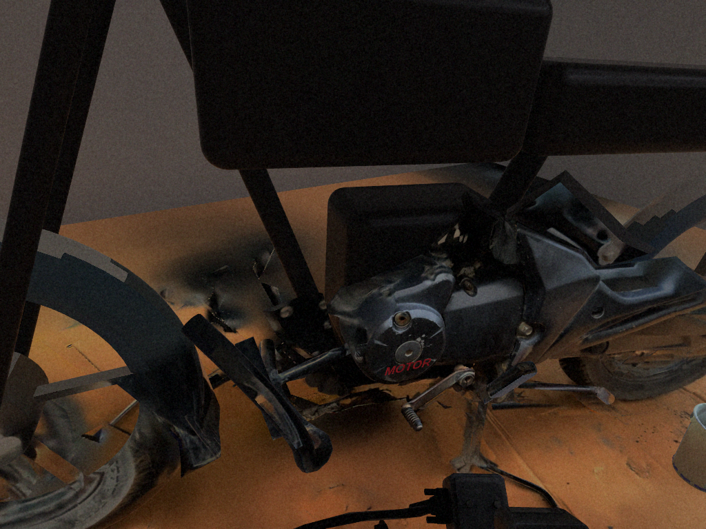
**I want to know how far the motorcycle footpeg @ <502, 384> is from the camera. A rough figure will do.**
0.67 metres

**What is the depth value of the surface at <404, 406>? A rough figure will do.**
0.68 metres

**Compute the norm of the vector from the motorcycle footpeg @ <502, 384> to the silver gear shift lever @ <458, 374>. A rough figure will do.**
0.07 metres

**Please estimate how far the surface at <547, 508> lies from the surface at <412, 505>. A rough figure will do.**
0.11 metres

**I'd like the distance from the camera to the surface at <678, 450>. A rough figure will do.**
0.97 metres

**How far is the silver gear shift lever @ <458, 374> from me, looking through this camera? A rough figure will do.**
0.72 metres

